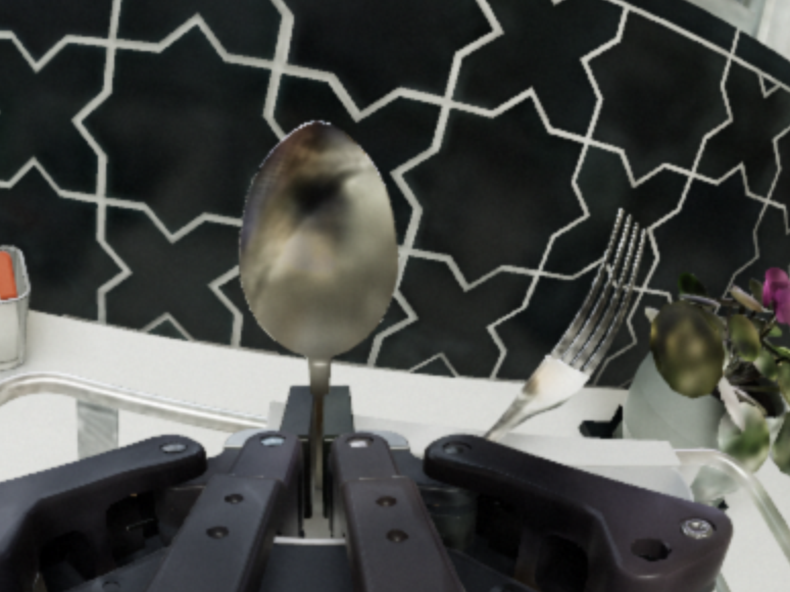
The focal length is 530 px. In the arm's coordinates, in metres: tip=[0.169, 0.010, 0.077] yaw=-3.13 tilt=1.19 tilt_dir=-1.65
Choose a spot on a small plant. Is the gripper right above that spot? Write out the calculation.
Small plant: pixel (727, 419)
Spot straight below the gripper: (288, 535)
Error right in the image ≈ 0.252 m
Error up in the image ≈ 0.062 m
Image right, in the arm's axes = (cos(yaw), sin(yaw)) = (cos(-3.13), sin(-3.13)) = (-1.000, -0.012)
Image up, in the arm's axes = (-sin(yaw), cos(yaw)) = (0.012, -1.000)
Move = error right × image right + error up × image up = 0.252 × (-1.000, -0.012) + 0.062 × (0.012, -1.000) = (-0.251, -0.065) m
Target = tip + move = (0.169, 0.010) + (-0.251, -0.065) = (-0.082, -0.055) m
Length of the move = √((-0.251)² + (-0.065)²) = 0.259 m
Lined up (within 0.02 m)? 0.259 ≥ 0.02, so no
